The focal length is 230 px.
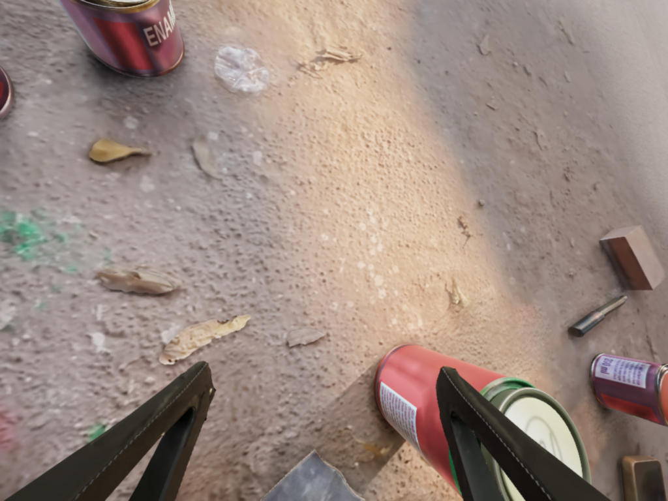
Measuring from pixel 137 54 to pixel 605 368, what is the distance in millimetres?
697

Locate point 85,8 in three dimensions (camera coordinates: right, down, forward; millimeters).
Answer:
(-183, -179, 173)

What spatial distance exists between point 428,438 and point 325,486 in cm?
12.4

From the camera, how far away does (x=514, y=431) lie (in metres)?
0.06

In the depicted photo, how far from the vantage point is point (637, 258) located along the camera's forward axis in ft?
1.31

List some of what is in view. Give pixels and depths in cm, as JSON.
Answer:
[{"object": "purple paint can", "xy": [615, 393], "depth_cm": 33.6}, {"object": "dry leaf", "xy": [196, 332], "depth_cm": 20.8}, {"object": "brown block", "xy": [625, 248], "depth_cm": 40.5}]

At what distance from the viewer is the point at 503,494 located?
12.6 cm

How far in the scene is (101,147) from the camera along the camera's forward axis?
0.21m

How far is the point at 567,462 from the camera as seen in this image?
0.471ft

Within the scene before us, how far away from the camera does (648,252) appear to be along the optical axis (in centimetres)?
40.7

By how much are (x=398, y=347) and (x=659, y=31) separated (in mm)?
1263

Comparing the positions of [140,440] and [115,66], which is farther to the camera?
[115,66]

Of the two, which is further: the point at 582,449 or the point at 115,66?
the point at 115,66

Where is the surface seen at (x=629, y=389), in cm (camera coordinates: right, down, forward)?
(41.0, 19.3, 32.4)

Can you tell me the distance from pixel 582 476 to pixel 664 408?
308 millimetres

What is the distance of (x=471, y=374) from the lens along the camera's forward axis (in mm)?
176

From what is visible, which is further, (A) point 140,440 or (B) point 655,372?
(B) point 655,372

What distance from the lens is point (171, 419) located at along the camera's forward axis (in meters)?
0.07
